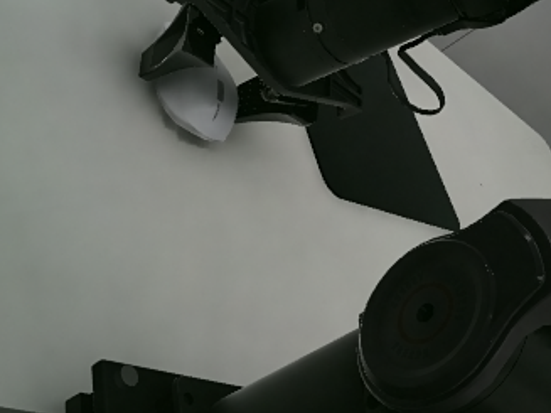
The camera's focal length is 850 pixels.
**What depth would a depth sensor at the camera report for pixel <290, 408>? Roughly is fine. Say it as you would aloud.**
thirty-two centimetres

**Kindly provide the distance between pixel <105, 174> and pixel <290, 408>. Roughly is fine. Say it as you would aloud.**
twenty-two centimetres

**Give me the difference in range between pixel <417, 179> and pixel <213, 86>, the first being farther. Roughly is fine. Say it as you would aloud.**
twenty-eight centimetres

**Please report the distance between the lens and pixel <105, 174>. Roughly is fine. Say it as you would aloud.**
forty-nine centimetres

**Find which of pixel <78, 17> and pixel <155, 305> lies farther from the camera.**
pixel <78, 17>

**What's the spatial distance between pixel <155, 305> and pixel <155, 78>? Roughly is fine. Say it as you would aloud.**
sixteen centimetres

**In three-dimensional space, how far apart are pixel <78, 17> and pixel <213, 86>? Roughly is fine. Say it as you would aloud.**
nine centimetres

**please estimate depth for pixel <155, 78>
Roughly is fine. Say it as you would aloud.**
fifty-five centimetres

